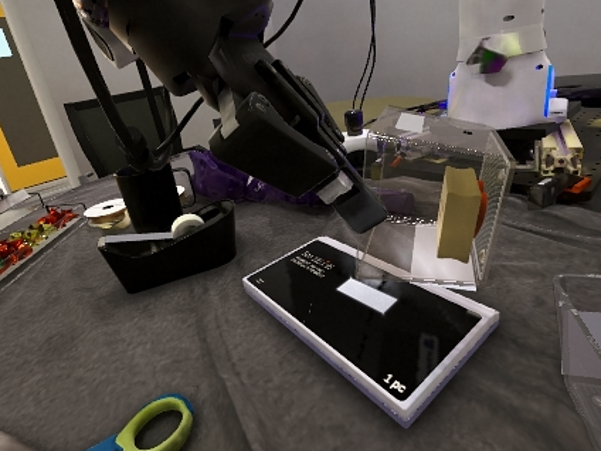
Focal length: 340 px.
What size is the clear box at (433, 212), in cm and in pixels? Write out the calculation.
Physical span ≈ 11.2 cm
Opposite edges: (426, 284), (444, 116)
Apparent span = √((444 - 426)² + (284 - 116)²) = 169 px
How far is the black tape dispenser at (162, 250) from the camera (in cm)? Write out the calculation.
Physical span ≈ 14.3 cm
Opposite edges: (110, 267), (235, 228)
Apparent span = √((235 - 110)² + (267 - 228)²) = 131 px
Distance from the camera = focal length × physical span / apparent span = 340 × 14.3 / 131 = 37.1 cm
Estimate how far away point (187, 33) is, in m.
0.150
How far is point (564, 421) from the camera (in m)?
0.190
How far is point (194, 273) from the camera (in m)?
0.405
